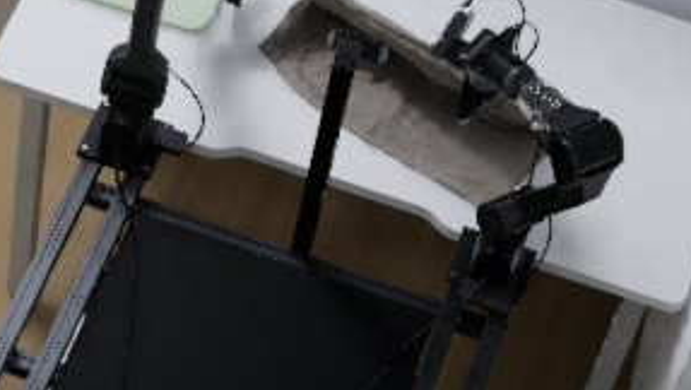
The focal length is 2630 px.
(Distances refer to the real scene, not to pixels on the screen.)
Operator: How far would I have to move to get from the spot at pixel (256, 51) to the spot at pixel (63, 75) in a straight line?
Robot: The segment joining the spot at pixel (256, 51) and the spot at pixel (63, 75) has a length of 0.33 m.
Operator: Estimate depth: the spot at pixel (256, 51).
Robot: Looking through the camera, the spot at pixel (256, 51) is about 4.38 m away.
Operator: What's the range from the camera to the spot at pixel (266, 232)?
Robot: The distance between the camera and the spot at pixel (266, 232) comes out to 5.03 m.
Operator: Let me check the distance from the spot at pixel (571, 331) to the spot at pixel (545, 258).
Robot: The direct distance between the spot at pixel (571, 331) and the spot at pixel (545, 258) works out to 0.81 m.
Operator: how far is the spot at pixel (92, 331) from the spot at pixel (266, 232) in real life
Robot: A straight line from the spot at pixel (266, 232) to the spot at pixel (92, 331) would be 1.08 m long.
